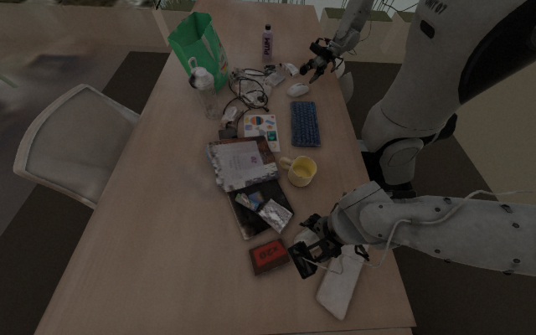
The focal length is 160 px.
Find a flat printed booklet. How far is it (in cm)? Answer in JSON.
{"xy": [225, 157], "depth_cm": 64.2}
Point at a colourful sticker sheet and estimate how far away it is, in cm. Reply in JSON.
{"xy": [264, 126], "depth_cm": 77.8}
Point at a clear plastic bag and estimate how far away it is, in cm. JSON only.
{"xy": [238, 74], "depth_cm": 89.9}
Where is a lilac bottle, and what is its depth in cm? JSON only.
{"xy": [267, 42], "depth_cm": 93.5}
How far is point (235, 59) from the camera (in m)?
1.023
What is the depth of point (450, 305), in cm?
110.1
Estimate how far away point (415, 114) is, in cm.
54.4
